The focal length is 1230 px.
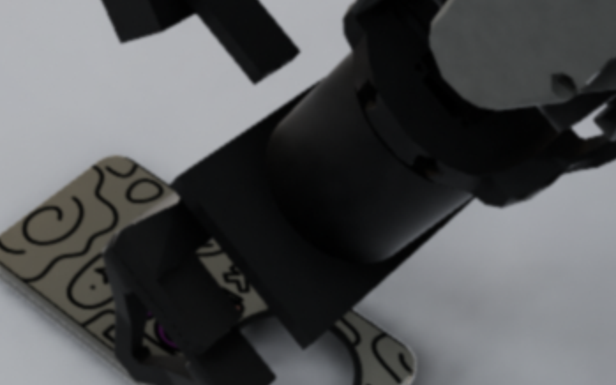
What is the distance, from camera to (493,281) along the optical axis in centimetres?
51.4

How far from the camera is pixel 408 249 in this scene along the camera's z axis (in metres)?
0.406

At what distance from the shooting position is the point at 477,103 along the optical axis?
0.300 m

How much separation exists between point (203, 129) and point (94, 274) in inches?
4.10

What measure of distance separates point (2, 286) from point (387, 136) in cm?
21.3

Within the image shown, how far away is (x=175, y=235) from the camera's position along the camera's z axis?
382mm

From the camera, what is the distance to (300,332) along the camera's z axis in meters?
0.370

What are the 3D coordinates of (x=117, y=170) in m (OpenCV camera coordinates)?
(-0.082, -0.009, 0.521)

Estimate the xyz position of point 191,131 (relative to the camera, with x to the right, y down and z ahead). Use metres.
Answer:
(-0.053, -0.028, 0.556)

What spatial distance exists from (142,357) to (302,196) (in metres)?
0.102

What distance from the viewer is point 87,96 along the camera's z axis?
0.566 meters

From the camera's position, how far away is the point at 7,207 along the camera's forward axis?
515mm

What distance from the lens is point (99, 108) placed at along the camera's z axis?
1.840 feet

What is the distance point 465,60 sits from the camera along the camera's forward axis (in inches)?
11.59

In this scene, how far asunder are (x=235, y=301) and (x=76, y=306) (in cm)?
6.2

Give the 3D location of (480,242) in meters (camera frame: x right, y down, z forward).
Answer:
(0.073, 0.021, 0.528)

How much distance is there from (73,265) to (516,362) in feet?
0.587
